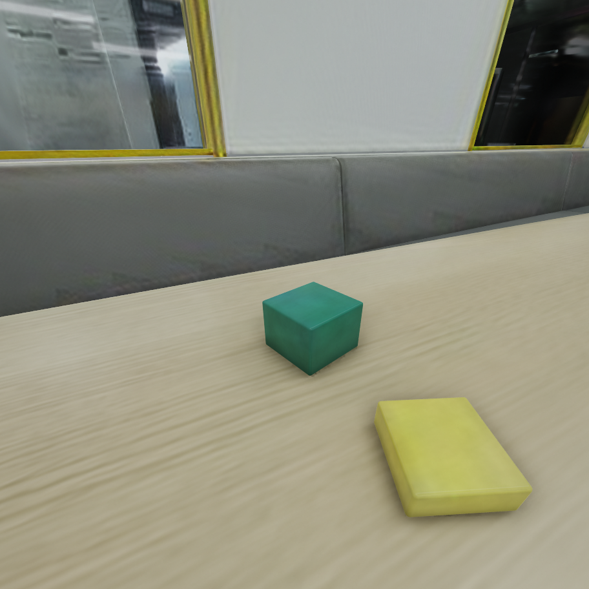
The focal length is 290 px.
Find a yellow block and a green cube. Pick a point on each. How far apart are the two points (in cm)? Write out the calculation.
Yellow block: pixel (430, 440), depth ≈ 8.4 cm
Green cube: pixel (303, 334), depth ≈ 11.4 cm
Offset in the image plane ≈ 4.8 cm
Depth offset = 11.4 - 8.4 = 3.0 cm
Total distance = √(offset in the image plane² + depth offset²) = √(4.8² + 3.0²) = 5.7 cm
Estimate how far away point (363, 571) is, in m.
0.067
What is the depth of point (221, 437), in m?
0.098
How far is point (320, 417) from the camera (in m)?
0.105
